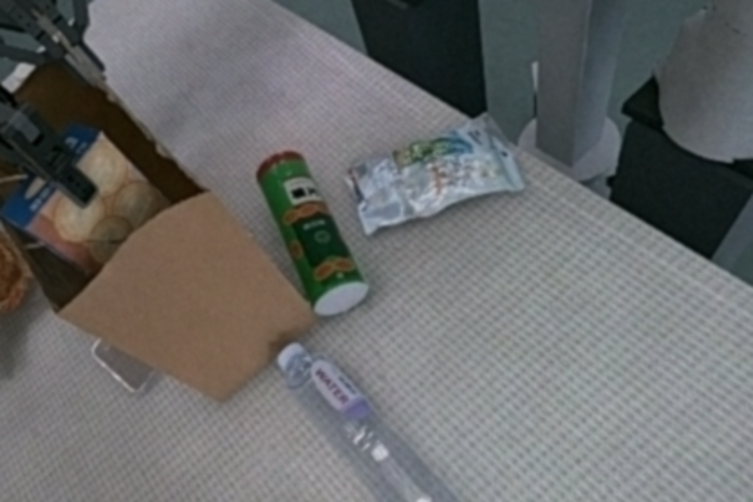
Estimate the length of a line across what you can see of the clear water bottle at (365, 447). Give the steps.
Actual size ≈ 5.2 cm
Endpoints: (348, 463), (389, 426)
Size in pixels = √((389 - 348)² + (463 - 426)²) = 55 px
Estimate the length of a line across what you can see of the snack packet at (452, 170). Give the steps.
Actual size ≈ 18.8 cm
Endpoints: (359, 205), (512, 148)
Size in pixels = √((512 - 359)² + (205 - 148)²) = 163 px
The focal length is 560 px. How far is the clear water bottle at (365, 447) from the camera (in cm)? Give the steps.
Distance = focal length × actual size / size in pixels = 560 × 5.2 / 55 = 52.9 cm
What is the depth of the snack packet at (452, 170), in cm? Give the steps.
Distance = focal length × actual size / size in pixels = 560 × 18.8 / 163 = 64.6 cm
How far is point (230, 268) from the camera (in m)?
0.499
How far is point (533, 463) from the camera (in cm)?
51.9
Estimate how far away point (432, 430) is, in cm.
56.2
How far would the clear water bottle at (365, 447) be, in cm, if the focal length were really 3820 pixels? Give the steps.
Distance = focal length × actual size / size in pixels = 3820 × 5.2 / 55 = 361.2 cm
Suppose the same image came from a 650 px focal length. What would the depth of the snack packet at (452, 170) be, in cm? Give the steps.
Distance = focal length × actual size / size in pixels = 650 × 18.8 / 163 = 75.0 cm
